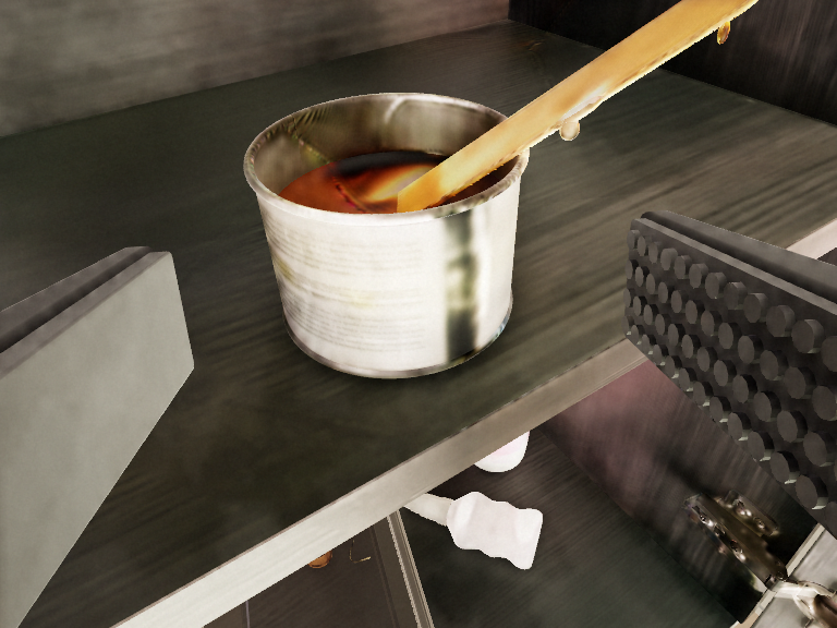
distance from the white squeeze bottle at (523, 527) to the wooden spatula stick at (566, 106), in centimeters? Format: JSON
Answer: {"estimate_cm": 39.8}
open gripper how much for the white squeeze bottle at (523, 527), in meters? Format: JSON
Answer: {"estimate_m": 0.043}
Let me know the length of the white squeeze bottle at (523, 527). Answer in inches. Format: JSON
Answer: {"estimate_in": 2.8}
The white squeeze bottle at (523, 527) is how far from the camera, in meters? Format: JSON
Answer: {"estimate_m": 0.466}
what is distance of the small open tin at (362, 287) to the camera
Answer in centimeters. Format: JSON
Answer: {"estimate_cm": 13.2}
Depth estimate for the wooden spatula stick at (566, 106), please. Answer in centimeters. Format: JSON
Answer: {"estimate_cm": 13.3}
